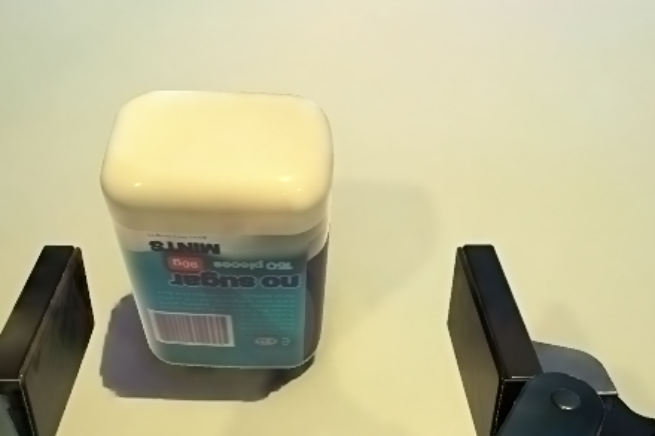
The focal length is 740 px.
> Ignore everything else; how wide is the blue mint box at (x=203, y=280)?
Approximately 5.5 centimetres.
